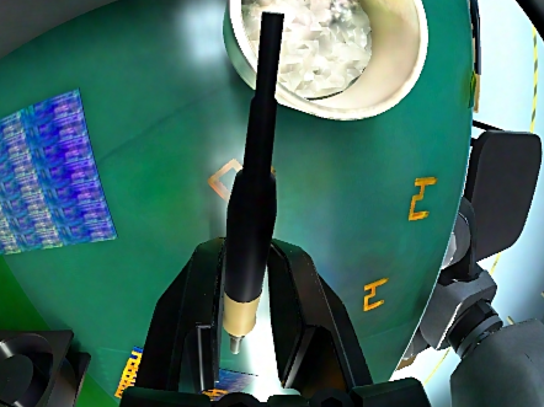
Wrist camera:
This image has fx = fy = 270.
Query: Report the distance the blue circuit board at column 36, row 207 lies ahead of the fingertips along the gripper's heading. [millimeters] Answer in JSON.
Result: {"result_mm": 50}
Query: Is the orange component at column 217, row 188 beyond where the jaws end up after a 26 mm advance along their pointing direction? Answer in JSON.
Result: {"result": true}
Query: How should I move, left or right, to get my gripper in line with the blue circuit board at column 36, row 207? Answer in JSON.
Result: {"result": "left"}
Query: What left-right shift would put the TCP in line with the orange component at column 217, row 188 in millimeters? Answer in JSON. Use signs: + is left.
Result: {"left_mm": 15}
